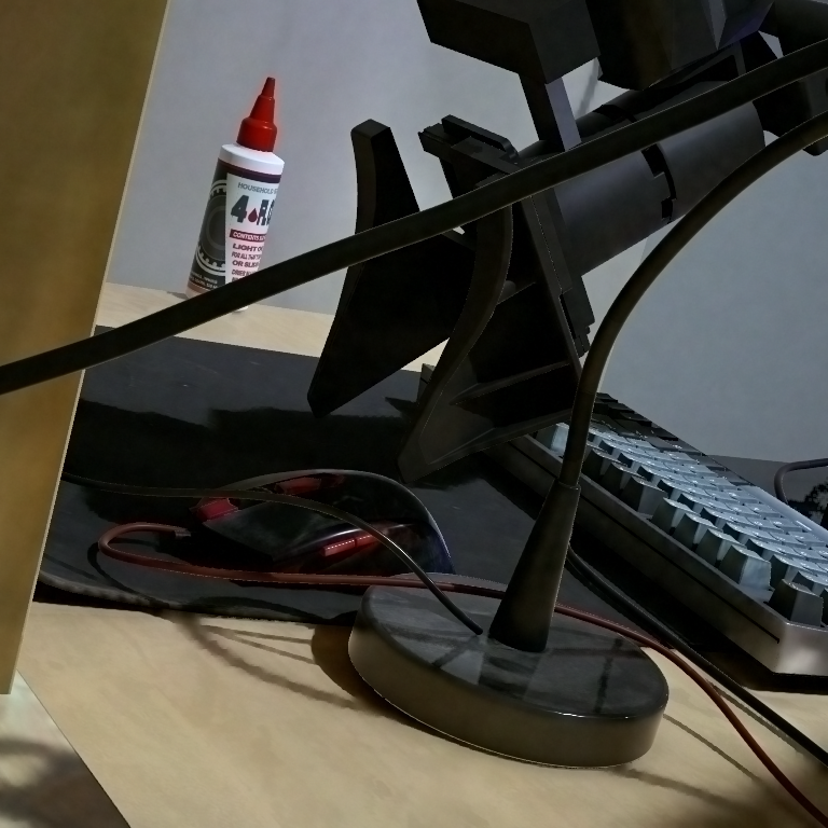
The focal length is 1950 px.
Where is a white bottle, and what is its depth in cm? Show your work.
Pixel: (239, 188)
Edges: (203, 218), (266, 234)
Apparent span = sqrt((266 - 203)^2 + (234 - 218)^2) = 65 px
Actual span ≈ 4.0 cm
Depth = focal length * actual span / apparent span = 1950 * 4.0 / 65 = 120.0 cm
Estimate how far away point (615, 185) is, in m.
0.778
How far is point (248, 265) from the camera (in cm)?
123.6
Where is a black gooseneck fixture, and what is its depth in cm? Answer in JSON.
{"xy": [437, 678], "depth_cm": 67.3}
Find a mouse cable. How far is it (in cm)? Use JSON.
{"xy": [334, 578], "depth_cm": 70.9}
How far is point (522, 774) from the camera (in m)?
0.663
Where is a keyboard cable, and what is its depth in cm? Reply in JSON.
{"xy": [636, 613], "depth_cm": 84.5}
